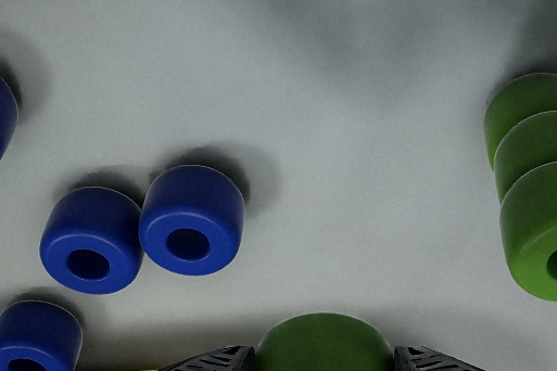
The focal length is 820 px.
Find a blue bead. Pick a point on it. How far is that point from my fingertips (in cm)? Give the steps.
Where the fingertips would meet: at (324, 362), depth: about 16.2 cm
Blue bead: at (191, 202), depth: about 21.4 cm
Forward = object depth - fingertip depth = 21.4 - 16.2 = 5.2 cm
Right of the fingertips: about -3.6 cm
Down from the fingertips: about -3.5 cm
Total distance = sqrt(forward^2 + right^2 + down^2) = sqrt(5.2^2 + (-3.6)^2 + (-3.5)^2) = 7.2 cm
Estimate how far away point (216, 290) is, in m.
0.264
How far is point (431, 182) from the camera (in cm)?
23.2
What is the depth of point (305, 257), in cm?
25.3
